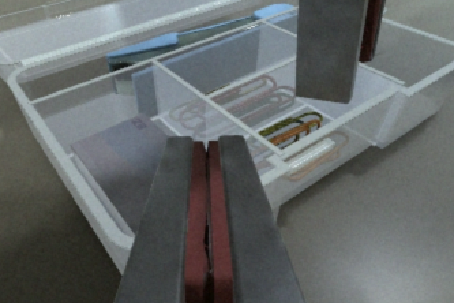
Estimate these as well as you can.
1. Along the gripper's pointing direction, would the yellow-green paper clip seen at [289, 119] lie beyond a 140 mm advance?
No.
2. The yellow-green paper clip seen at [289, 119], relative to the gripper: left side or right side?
Should be right.
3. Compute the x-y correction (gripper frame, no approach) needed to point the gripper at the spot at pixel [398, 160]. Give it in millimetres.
Move the gripper 68 mm to the right and 16 mm down.
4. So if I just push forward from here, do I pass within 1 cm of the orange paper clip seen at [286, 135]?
No.
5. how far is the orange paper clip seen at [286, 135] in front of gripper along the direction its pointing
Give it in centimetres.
4.0 cm in the pointing direction.
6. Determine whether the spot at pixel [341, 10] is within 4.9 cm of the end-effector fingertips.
No.
